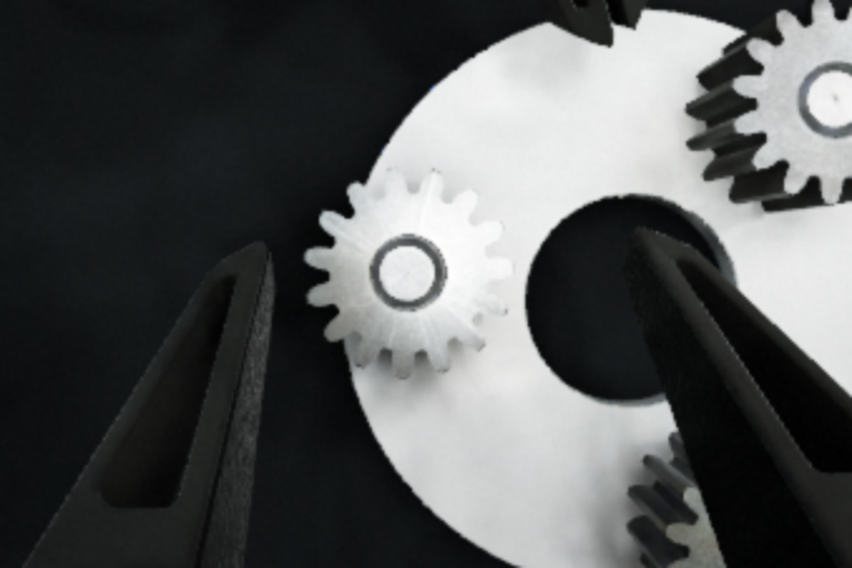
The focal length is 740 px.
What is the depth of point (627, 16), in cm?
13.5
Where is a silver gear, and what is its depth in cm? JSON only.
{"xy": [398, 222], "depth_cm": 14.7}
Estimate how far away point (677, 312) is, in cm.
10.0
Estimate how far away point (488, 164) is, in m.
0.173
